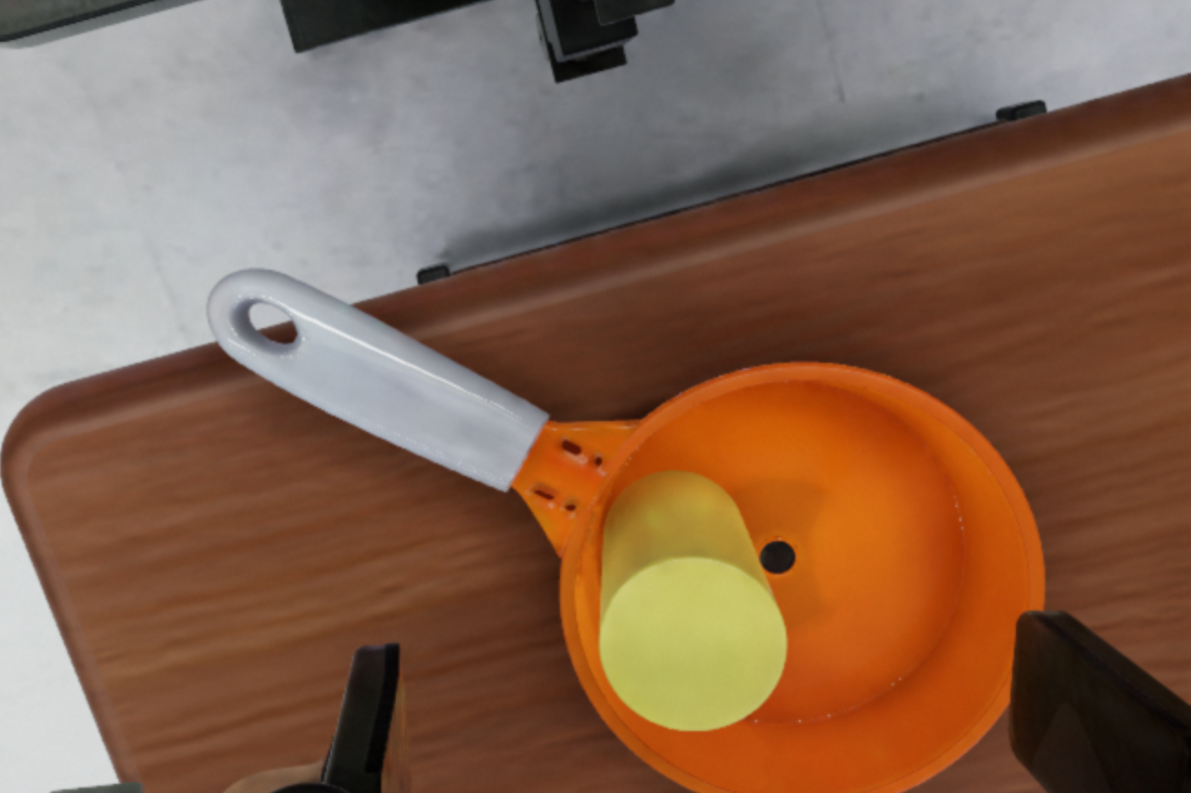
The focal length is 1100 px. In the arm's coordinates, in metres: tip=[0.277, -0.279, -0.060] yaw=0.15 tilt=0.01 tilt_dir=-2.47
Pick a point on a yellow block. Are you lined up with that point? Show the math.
Yellow block: at (675, 640)
Where the gripper would land: (685, 629)
Error right in the picture ≈ -0.002 m
Error up in the picture ≈ -0.002 m
Picture right, in the arm's axes = (cos(yaw), sin(yaw)) = (cos(0.15), sin(0.15)) = (0.989, 0.149)
Picture up, in the arm's axes = (-sin(yaw), cos(yaw)) = (-0.149, 0.989)
Move = error right × picture right + error up × picture up = -0.002 × (0.989, 0.149) + (-0.002) × (-0.149, 0.989) = (-0.002, -0.002) m
New position = tip + move = (0.277, -0.279) + (-0.002, -0.002) = (0.275, -0.281) m
Length of the move = √((-0.002)² + (-0.002)²) = 0.003 m
Lined up (within 0.02 m)? 0.003 < 0.02, so yes
